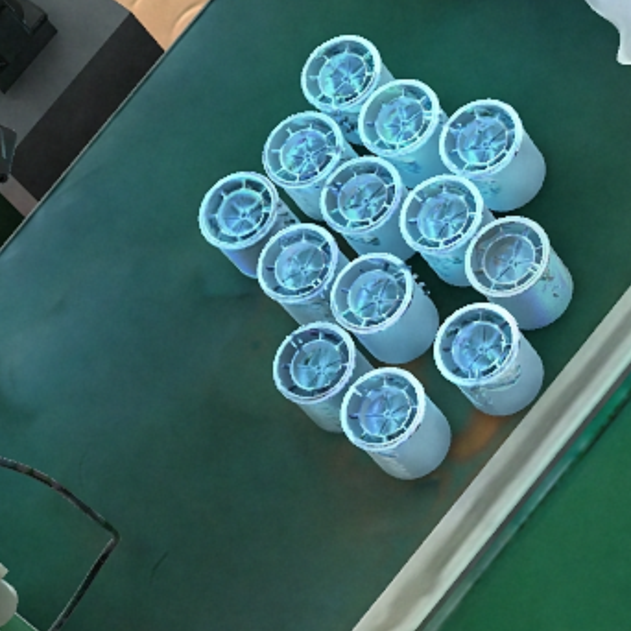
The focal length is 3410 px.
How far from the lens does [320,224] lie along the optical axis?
7.325 feet

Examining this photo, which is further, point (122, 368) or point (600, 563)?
point (122, 368)

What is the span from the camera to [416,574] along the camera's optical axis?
2.091 metres

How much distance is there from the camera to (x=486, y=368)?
2.082m

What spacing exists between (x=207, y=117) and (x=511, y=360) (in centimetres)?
34.0

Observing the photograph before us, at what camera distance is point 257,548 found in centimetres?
214.9

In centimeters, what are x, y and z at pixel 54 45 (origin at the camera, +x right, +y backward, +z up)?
(-18.2, -238.0, 18.9)

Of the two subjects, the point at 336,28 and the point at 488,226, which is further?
the point at 336,28

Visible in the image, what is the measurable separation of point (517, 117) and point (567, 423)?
0.653ft

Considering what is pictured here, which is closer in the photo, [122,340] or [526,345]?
[526,345]

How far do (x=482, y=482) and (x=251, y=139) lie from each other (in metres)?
0.320

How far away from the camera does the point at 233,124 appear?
2292mm

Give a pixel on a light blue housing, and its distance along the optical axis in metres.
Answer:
(318, 358), 2.139 metres

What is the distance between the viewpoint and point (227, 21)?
233.0 cm

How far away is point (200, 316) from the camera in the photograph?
7.342 feet

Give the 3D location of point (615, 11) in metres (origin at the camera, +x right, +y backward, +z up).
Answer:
(0.190, -2.163, 0.192)

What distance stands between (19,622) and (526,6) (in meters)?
0.522

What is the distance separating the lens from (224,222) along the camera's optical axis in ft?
7.245
